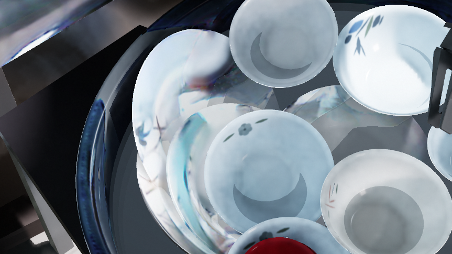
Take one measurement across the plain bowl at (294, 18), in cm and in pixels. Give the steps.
True size ≈ 13.6 cm
Edge pixels: (234, 60), (333, 10)
Size in the image = √((333 - 234)² + (60 - 10)²) = 111 px
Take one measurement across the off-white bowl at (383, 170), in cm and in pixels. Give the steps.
True size ≈ 15.0 cm
Edge pixels: (326, 177), (448, 238)
Size in the image = √((448 - 326)² + (238 - 177)²) = 136 px
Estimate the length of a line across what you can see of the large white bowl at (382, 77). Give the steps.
True size ≈ 13.9 cm
Edge pixels: (372, 110), (400, 4)
Size in the image = √((400 - 372)² + (110 - 4)²) = 110 px
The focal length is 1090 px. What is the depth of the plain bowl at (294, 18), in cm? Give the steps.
Depth = focal length · true size / size in the image = 1090 · 13.6 / 111 = 133.5 cm
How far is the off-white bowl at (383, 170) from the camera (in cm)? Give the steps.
Depth = focal length · true size / size in the image = 1090 · 15.0 / 136 = 120.2 cm
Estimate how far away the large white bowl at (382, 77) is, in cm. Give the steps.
Depth = focal length · true size / size in the image = 1090 · 13.9 / 110 = 137.7 cm
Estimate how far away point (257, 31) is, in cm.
140.0
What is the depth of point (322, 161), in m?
1.27
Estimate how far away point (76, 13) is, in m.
1.45
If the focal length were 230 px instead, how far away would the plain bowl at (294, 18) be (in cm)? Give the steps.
Depth = focal length · true size / size in the image = 230 · 13.6 / 111 = 28.2 cm
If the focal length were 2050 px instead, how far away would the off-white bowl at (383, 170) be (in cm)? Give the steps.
Depth = focal length · true size / size in the image = 2050 · 15.0 / 136 = 226.1 cm
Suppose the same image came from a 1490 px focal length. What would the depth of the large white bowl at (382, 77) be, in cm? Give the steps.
Depth = focal length · true size / size in the image = 1490 · 13.9 / 110 = 188.3 cm
